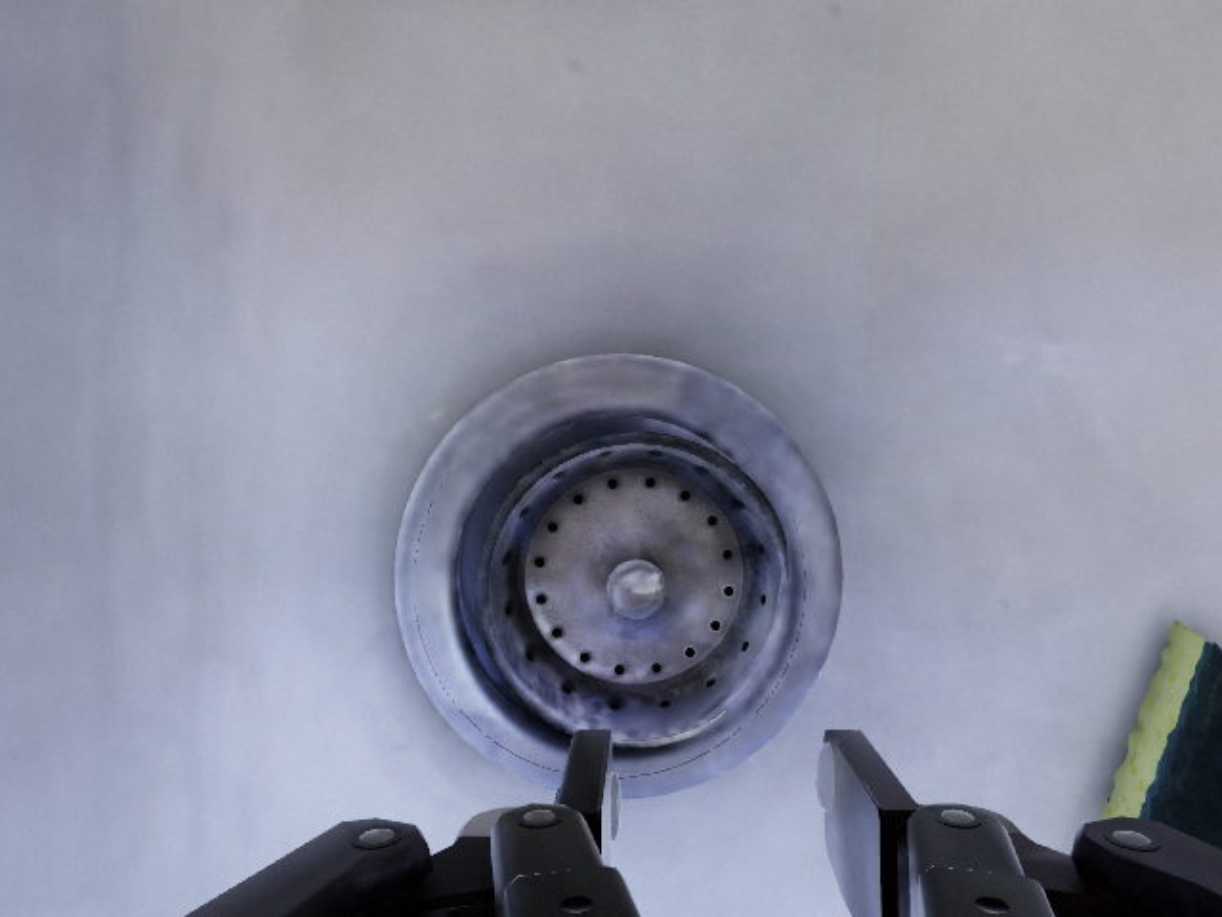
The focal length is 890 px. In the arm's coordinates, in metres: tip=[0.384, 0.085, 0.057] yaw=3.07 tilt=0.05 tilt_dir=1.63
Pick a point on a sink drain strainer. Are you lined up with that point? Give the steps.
Sink drain strainer: pixel (621, 532)
Going straight down, the gripper lands at: (689, 644)
Gap right in the picture: about -0.018 m
Gap up in the picture: about 0.032 m
Picture right, in the arm's axes = (cos(yaw), sin(yaw)) = (cos(3.07), sin(3.07)) = (-0.997, 0.072)
Picture up, in the arm's axes = (-sin(yaw), cos(yaw)) = (-0.072, -0.997)
Move = gap right * picture right + gap up * picture up = -0.018 * (-0.997, 0.072) + 0.032 * (-0.072, -0.997) = (0.016, -0.033) m
Goal = tip + move = (0.384, 0.085) + (0.016, -0.033) = (0.400, 0.052) m
Length of the move = sqrt(0.016^2 + (-0.033)^2) = 0.037 m
Lined up (within 0.02 m)? 0.037 >= 0.02, so no
